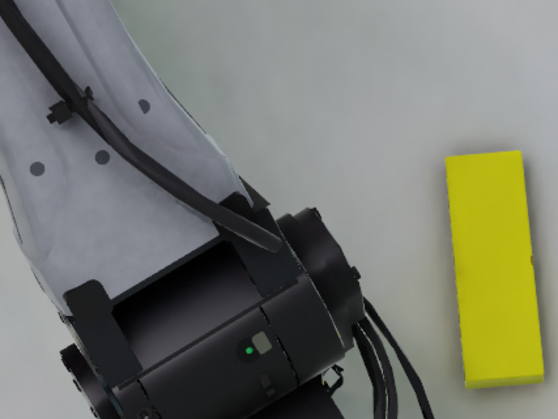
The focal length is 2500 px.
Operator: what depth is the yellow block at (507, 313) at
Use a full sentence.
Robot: The camera sees the yellow block at (507, 313) at a depth of 99.3 centimeters.
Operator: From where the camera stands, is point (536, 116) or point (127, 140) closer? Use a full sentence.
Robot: When point (536, 116) and point (127, 140) are compared by distance to the camera, the closer is point (127, 140).
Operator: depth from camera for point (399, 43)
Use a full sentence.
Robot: The depth at point (399, 43) is 105.1 centimeters.
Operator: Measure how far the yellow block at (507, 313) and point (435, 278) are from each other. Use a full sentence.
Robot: From the yellow block at (507, 313) to point (435, 278) it is 3.7 centimeters.
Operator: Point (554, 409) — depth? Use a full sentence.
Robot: Measured from the camera, point (554, 409) is 99.1 centimeters away.
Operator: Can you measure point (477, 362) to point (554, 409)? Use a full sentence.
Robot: The actual distance between point (477, 362) and point (554, 409) is close to 3.6 centimeters.
